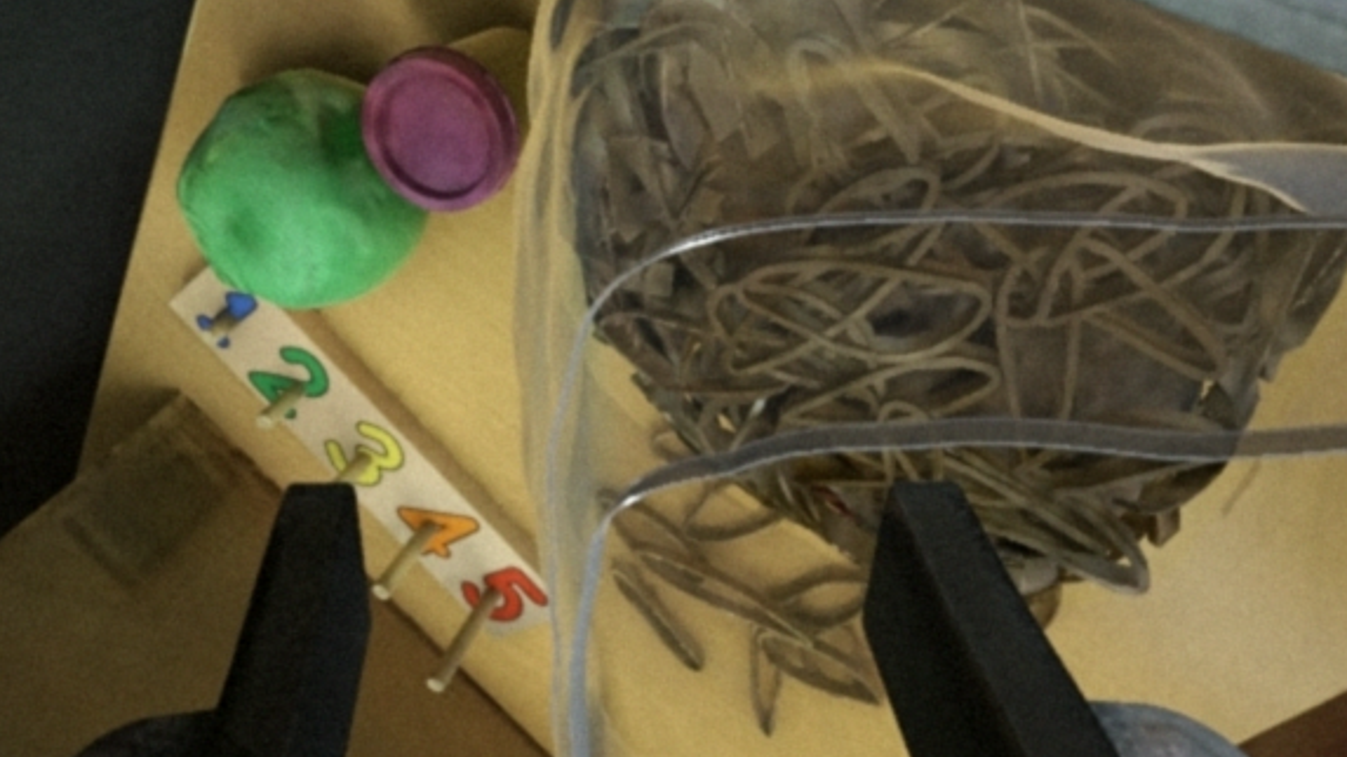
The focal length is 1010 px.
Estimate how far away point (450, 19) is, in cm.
33.7
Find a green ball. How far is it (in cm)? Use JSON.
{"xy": [273, 165], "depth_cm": 30.9}
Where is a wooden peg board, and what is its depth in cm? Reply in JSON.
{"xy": [379, 461], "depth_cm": 43.4}
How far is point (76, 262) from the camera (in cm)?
49.6
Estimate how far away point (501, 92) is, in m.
0.28
